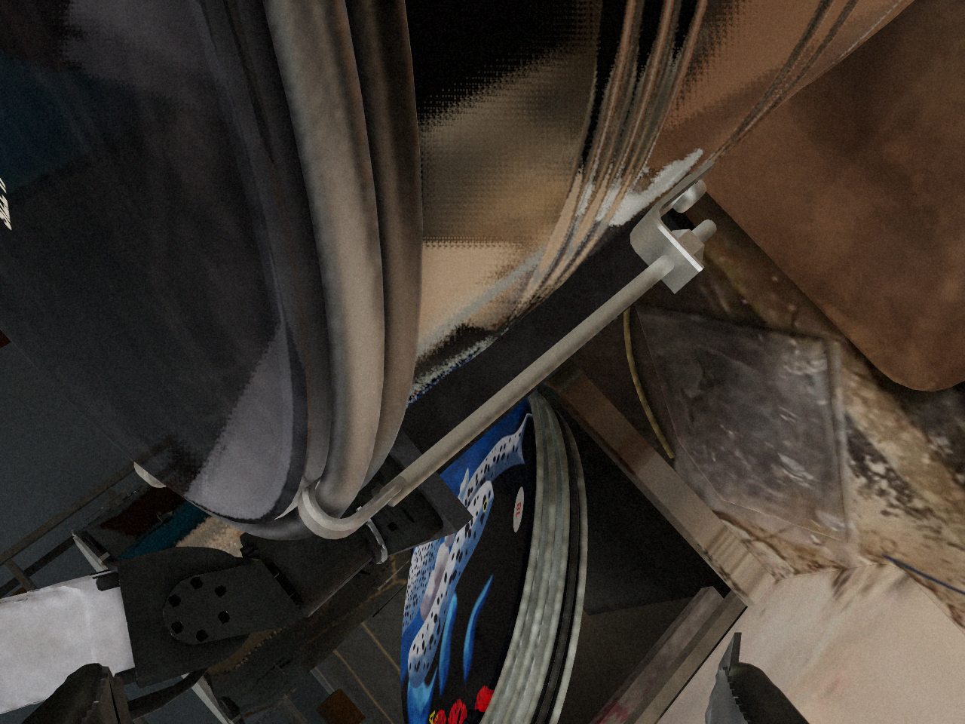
To center on the spot at column 778, row 92, the arm must translate right.
To center on the spot at column 62, row 63, the arm must translate left.
To center on the spot at column 320, row 363, the arm must translate left.
